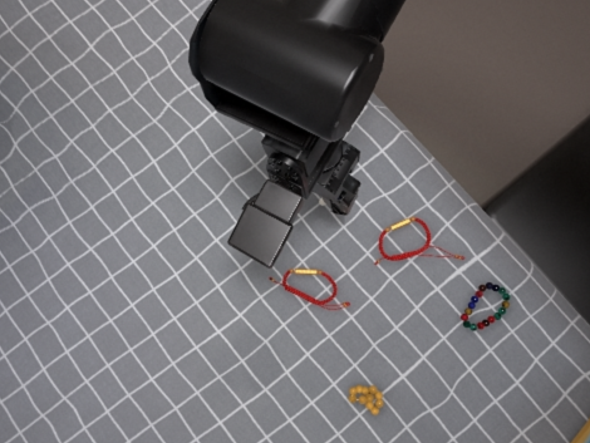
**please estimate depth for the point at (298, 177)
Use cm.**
About 48cm

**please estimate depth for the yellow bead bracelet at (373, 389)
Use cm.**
About 75cm

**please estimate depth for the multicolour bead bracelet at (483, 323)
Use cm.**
About 75cm

